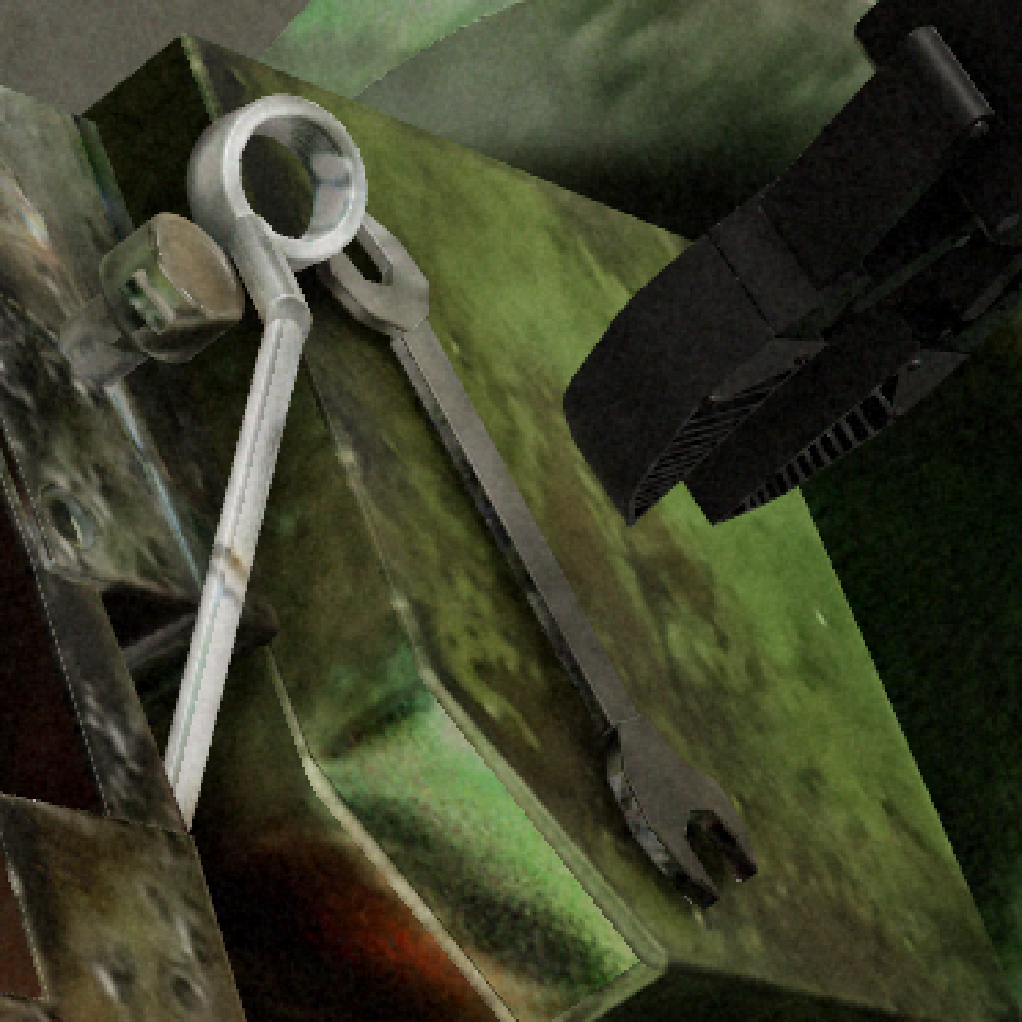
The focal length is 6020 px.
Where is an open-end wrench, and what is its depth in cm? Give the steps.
Location: (641, 754)
Endpoints: (367, 280), (686, 827)
Size in pixels = sqrt((686 - 367)^2 + (827 - 280)^2) = 633 px
Real size ≈ 13.7 cm
Distance from the camera = focal length * real size / size in pixels = 6020 * 13.7 / 633 = 130.3 cm
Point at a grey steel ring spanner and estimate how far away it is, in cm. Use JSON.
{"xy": [210, 182], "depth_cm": 125.5}
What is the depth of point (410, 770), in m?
1.24
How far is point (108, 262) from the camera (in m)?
1.24
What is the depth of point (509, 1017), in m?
1.25
